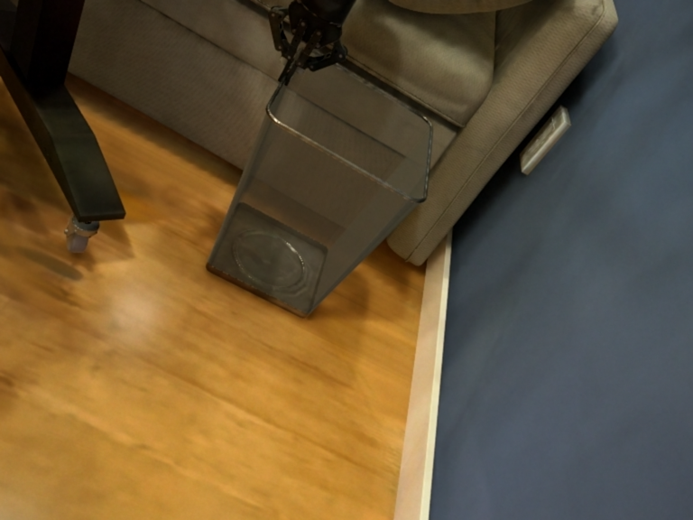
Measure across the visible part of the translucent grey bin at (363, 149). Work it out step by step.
Actual size ≈ 41.8 cm
Opposite edges: (271, 303), (378, 88)
Apparent size = sqrt((378 - 271)^2 + (303 - 88)^2) = 240 px
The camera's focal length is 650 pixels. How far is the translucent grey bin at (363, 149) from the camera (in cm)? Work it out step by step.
Depth = focal length * actual size / apparent size = 650 * 41.8 / 240 = 113.2 cm
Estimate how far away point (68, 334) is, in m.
0.921
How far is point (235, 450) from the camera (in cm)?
92.4
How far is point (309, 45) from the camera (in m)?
0.948
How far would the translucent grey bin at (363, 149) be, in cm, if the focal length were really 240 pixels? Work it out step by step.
Depth = focal length * actual size / apparent size = 240 * 41.8 / 240 = 41.8 cm
